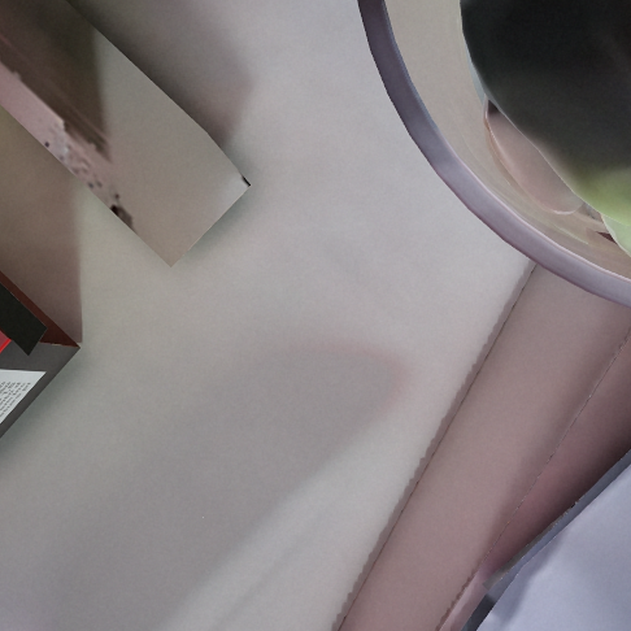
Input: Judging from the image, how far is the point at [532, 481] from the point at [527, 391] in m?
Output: 0.024 m
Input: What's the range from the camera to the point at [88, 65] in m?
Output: 0.408 m
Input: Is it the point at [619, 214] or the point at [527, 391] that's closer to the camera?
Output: The point at [619, 214]
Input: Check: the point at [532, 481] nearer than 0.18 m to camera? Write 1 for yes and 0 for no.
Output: 0
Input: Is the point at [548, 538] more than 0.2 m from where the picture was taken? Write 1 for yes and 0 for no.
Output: 1
